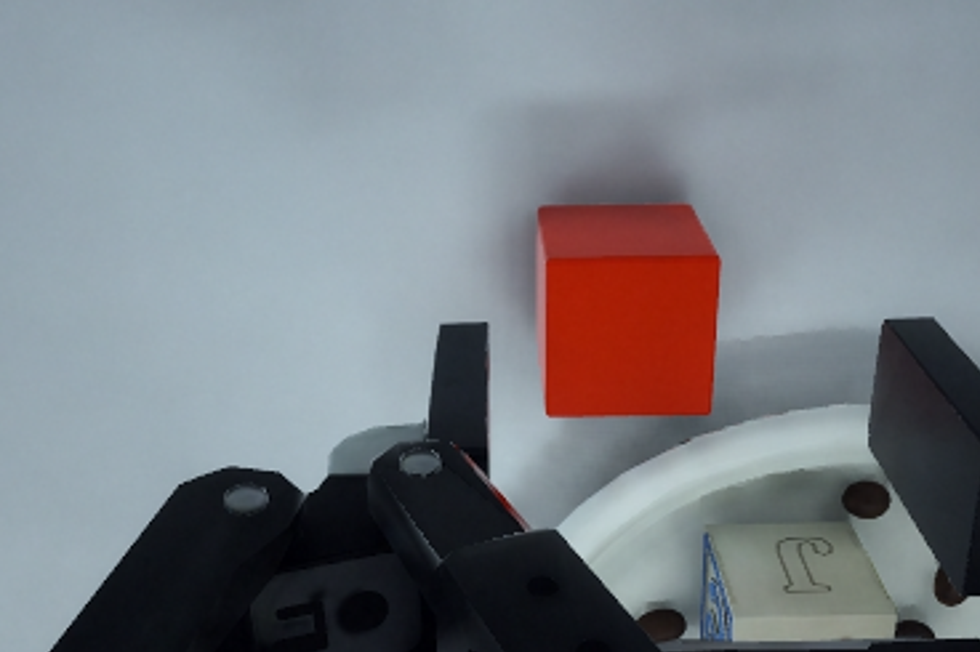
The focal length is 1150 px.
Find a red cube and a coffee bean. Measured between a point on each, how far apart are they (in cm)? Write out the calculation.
Red cube: pixel (624, 262), depth ≈ 18.8 cm
Coffee bean: pixel (869, 496), depth ≈ 23.0 cm
Difference across the image ≈ 7.1 cm
Depth difference = 23.0 − 18.8 = 4.2 cm
Distance = √(difference across the image² + depth difference²) = √(7.1² + 4.2²) = 8.2 cm
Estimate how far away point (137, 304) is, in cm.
22.6
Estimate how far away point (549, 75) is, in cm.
20.6
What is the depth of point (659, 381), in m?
0.196
